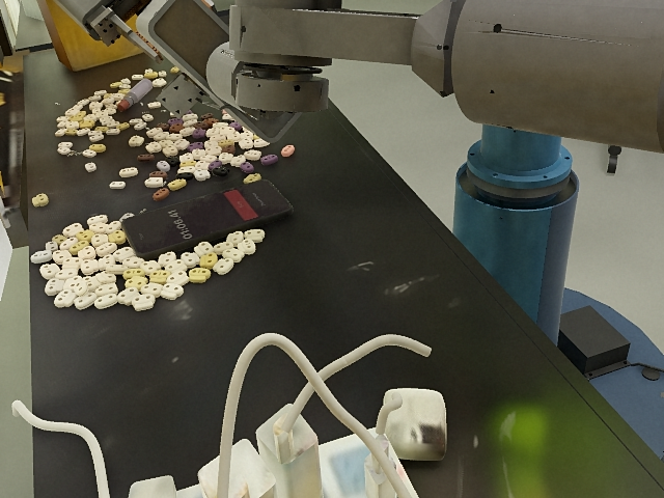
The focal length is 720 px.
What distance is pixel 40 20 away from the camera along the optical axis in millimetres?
1342

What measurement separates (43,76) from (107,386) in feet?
2.324

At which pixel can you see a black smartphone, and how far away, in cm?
(161, 228), 71.2 cm

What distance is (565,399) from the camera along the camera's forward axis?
0.515 meters

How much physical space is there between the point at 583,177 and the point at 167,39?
1.883 metres

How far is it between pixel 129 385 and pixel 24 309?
1416 mm

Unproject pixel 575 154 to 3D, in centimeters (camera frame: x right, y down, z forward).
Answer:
(78.6, -30.7, 233.0)

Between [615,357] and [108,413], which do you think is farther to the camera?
[615,357]

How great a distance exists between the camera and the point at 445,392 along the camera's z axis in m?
0.527

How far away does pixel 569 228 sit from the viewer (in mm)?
959

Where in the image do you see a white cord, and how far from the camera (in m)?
(242,364), 0.325 m

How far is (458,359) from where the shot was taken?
21.83 inches

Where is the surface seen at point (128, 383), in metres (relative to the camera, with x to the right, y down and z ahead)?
(-0.156, 0.103, 0.552)

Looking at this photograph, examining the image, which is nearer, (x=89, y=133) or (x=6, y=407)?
(x=89, y=133)

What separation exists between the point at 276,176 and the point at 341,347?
288 millimetres

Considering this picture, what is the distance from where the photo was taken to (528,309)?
0.999 m

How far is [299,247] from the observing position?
0.688m

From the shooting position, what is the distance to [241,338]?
23.10 inches

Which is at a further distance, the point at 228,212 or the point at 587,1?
the point at 228,212
